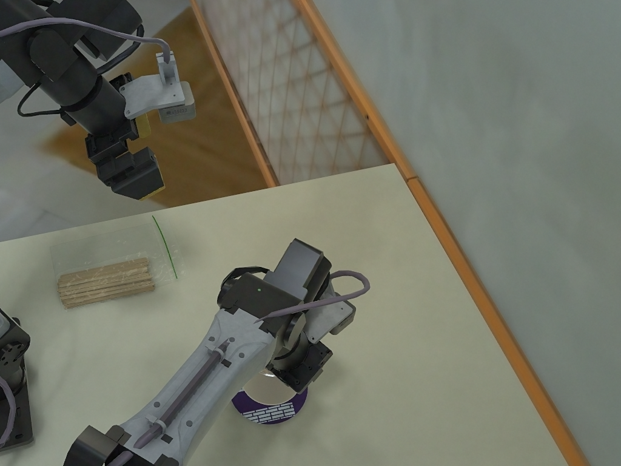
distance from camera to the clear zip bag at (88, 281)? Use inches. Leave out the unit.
42.7

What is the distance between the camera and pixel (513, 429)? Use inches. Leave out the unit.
40.2

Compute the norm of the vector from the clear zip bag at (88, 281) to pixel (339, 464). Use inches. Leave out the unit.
19.2

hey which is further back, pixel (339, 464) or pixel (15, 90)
pixel (339, 464)

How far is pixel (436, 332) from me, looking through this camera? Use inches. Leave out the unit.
43.7

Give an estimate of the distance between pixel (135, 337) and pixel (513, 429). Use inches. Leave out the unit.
23.4

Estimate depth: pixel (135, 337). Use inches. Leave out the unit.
41.1

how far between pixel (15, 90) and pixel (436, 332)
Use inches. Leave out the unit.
29.1

